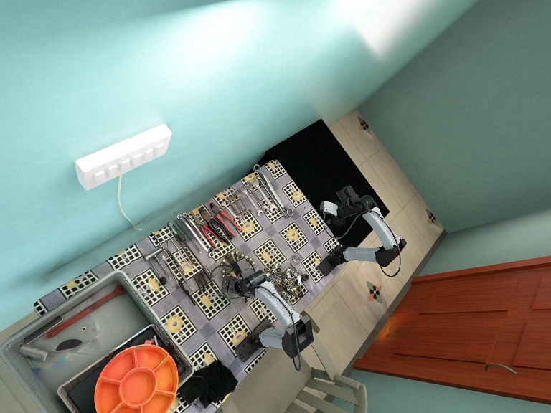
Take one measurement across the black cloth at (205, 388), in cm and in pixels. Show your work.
Physical size ≈ 19.9 cm
Endpoints: (187, 403), (229, 369)
Apparent size = sqrt((229 - 187)^2 + (403 - 369)^2) = 54 px
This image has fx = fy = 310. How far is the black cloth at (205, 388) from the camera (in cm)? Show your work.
Depth = focal length * physical size / apparent size = 310 * 19.9 / 54 = 114.2 cm
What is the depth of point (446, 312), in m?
2.18
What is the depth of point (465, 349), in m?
1.78
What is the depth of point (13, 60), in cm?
33.9
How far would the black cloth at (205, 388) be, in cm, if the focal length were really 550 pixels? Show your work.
Depth = focal length * physical size / apparent size = 550 * 19.9 / 54 = 202.7 cm
